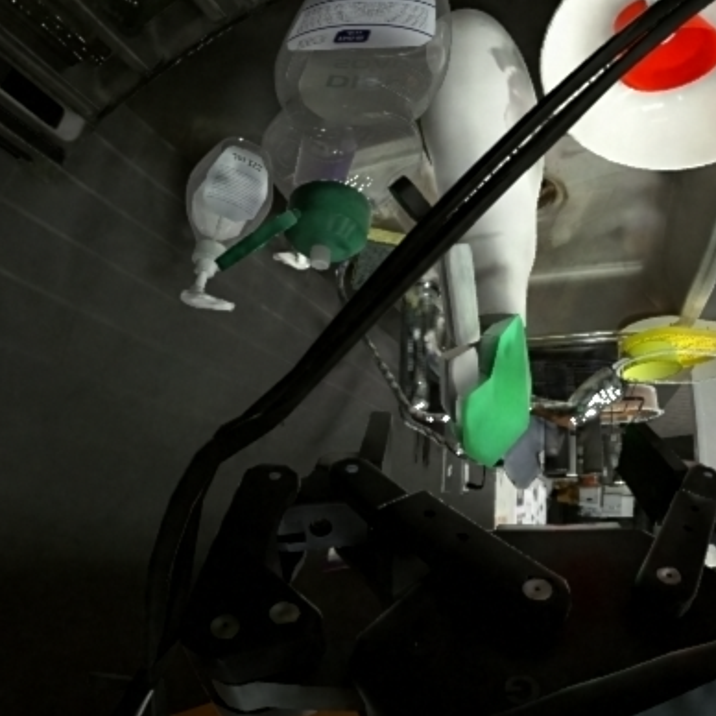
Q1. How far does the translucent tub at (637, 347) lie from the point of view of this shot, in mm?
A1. 618 mm.

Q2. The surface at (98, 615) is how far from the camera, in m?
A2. 0.274 m.

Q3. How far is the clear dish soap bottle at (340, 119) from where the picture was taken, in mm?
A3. 143 mm.

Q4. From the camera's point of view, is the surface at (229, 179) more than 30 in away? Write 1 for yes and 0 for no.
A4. 0

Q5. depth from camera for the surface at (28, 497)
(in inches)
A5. 9.8 in.

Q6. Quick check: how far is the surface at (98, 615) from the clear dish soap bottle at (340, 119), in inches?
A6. 14.9 in.

